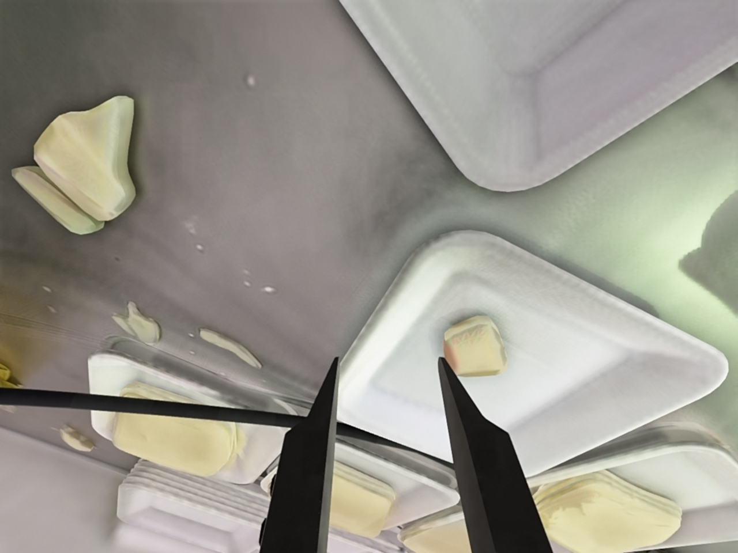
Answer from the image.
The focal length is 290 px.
Please estimate the fingertips' distance from the black power cord located at (173,411). [m]

0.143 m

What lateral correction lines the TCP up with the yellow cheese scrap located at (93,170)? [m]

left: 0.124 m

Tell me whether the square cheese scrap located at (469,351) is left or right of the end effector.

right

what's the side-to-side gap from the fingers to pixel (601,325)
[m]

right: 0.096 m

Left/right offset of pixel (410,249) with respect to the end effector? [m]

right: 0.011 m

